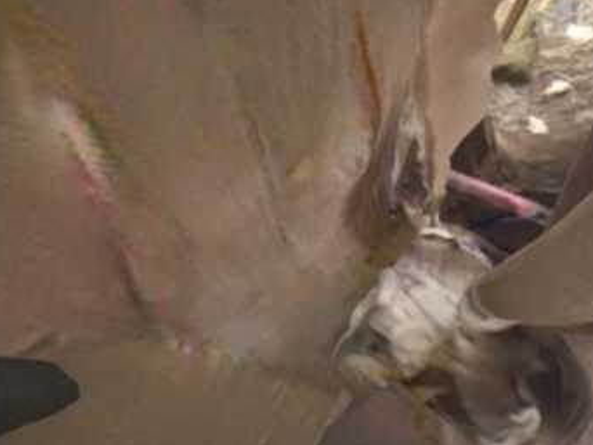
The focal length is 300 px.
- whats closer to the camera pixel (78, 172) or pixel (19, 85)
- Pixel (19, 85) sits closer.
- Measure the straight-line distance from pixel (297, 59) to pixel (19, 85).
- I get 95 mm.
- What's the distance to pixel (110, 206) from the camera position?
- 112 mm or so.
